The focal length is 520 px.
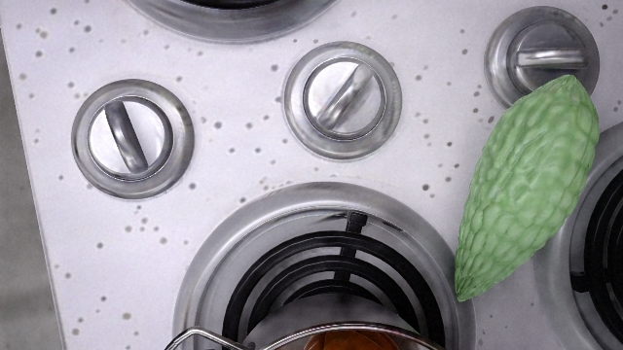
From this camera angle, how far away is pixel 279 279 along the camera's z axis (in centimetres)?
20.9

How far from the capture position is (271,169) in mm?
227

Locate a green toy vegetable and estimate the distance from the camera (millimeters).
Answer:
(513, 210), 195 millimeters

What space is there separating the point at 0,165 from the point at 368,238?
0.787 m

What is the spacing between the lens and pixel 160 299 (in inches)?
8.83

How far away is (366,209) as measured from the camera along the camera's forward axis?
0.217m

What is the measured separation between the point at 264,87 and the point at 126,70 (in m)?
0.060

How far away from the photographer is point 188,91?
22.6 centimetres

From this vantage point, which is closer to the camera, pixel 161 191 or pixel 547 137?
pixel 547 137

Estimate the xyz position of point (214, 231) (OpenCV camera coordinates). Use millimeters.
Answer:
(-41, 24, 221)

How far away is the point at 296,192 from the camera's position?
0.718 ft

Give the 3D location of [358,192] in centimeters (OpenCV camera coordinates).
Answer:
(2.0, 0.8, 22.0)

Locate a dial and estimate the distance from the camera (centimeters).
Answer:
(124,152), 20.5 centimeters

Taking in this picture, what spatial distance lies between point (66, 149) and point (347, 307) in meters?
0.139

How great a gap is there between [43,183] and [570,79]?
22.2 centimetres

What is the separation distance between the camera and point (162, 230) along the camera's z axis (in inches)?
8.85

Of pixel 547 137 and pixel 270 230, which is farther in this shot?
pixel 270 230

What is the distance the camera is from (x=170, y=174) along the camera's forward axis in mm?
220
